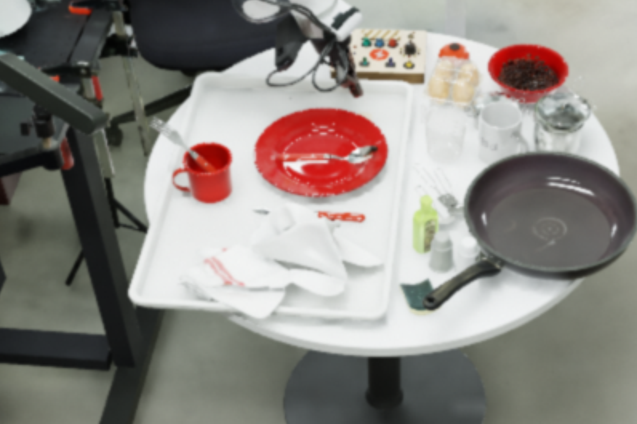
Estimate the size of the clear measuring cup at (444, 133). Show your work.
Actual size ≈ 11.0 cm
Edge pixels: (444, 105), (444, 162)
Apparent size = 162 - 105 = 57 px
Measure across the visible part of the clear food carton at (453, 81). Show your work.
Actual size ≈ 10.2 cm
Edge pixels: (431, 72), (477, 92)
Apparent size = √((477 - 431)² + (92 - 72)²) = 50 px
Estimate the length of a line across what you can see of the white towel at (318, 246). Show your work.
Actual size ≈ 13.2 cm
Edge pixels: (292, 281), (339, 220)
Apparent size = √((339 - 292)² + (281 - 220)²) = 77 px
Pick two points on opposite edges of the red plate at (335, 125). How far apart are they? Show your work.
Actual size ≈ 26.1 cm
Edge pixels: (252, 152), (388, 152)
Apparent size = 388 - 252 = 136 px
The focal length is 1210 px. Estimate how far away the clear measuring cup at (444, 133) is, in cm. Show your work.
Distance = focal length × actual size / apparent size = 1210 × 11.0 / 57 = 233.5 cm
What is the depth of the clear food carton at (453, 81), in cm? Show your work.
Distance = focal length × actual size / apparent size = 1210 × 10.2 / 50 = 246.8 cm
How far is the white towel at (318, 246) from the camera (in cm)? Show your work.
Distance = focal length × actual size / apparent size = 1210 × 13.2 / 77 = 207.4 cm
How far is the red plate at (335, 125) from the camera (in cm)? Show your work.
Distance = focal length × actual size / apparent size = 1210 × 26.1 / 136 = 232.2 cm
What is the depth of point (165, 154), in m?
2.361
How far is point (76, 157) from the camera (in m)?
2.329
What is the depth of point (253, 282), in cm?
206.3
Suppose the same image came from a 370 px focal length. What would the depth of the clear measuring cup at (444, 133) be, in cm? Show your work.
Distance = focal length × actual size / apparent size = 370 × 11.0 / 57 = 71.4 cm
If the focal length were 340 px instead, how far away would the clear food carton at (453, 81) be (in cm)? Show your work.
Distance = focal length × actual size / apparent size = 340 × 10.2 / 50 = 69.4 cm
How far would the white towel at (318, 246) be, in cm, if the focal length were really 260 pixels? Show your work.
Distance = focal length × actual size / apparent size = 260 × 13.2 / 77 = 44.6 cm
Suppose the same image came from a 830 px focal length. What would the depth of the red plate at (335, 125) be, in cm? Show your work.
Distance = focal length × actual size / apparent size = 830 × 26.1 / 136 = 159.3 cm
